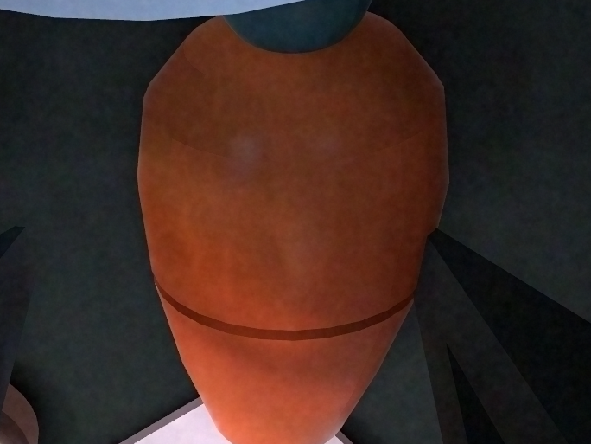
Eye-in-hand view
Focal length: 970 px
Give me the range from the camera to the orange carrot near (291, 184). Round it. Answer in a sentence. From where the picture was taken, the orange carrot near (291, 184) is about 5 inches away.
Has the point at (471, 416) got more than 2.2 inches of space between it and the camera? Reply YES or NO. YES
How far does the point at (540, 412) lie from the point of view of this shot? Round it. Answer in a sentence. Relative to the camera, the point at (540, 412) sits at a depth of 4 inches.
